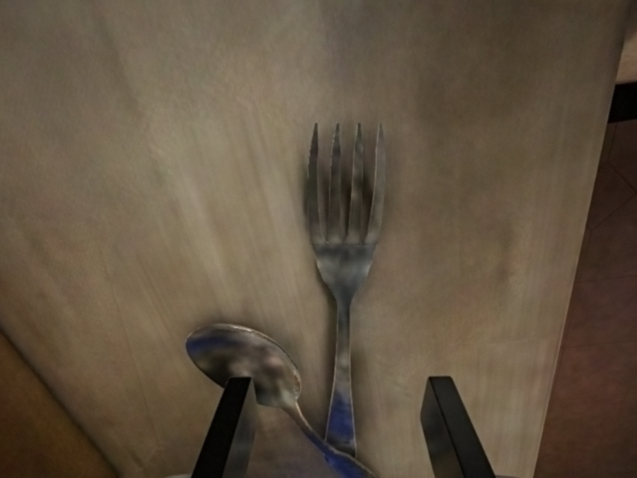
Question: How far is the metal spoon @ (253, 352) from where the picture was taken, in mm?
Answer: 148 mm

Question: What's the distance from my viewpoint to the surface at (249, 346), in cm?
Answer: 14.5 cm

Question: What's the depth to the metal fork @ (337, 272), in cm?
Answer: 12.2 cm

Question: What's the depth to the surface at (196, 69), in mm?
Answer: 99 mm

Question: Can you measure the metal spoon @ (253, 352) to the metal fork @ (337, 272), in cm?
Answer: 6.4 cm

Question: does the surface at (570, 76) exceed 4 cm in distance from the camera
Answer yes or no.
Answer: Yes

